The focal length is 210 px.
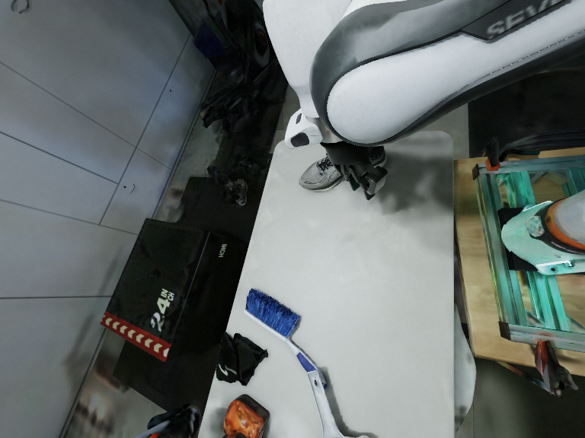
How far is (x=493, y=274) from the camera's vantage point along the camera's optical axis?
583 mm

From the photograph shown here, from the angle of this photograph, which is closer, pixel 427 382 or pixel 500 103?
pixel 427 382

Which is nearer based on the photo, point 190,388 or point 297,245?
point 297,245

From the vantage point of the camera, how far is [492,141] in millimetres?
638

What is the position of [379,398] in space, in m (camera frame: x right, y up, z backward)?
(0.205, -0.423, -0.484)

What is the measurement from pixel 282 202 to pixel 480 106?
1.739 meters

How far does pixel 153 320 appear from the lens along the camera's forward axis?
4.001 feet

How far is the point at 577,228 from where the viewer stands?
385mm

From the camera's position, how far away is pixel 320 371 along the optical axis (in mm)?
534

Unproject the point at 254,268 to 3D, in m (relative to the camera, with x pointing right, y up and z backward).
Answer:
(-0.131, -0.168, -0.703)

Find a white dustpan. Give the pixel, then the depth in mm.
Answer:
(330,429), 459 mm

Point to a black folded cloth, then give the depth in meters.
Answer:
[227,372], 0.592 meters

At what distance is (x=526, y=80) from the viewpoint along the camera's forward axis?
1.436m

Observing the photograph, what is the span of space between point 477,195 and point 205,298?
1.457 m

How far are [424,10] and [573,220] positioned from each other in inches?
21.57

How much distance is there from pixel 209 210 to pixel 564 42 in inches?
84.22

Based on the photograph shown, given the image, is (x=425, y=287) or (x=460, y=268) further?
(x=460, y=268)

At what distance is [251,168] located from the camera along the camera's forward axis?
1852 mm

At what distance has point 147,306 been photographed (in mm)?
1267

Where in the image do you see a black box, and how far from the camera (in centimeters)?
(194, 266), 124.3 centimeters
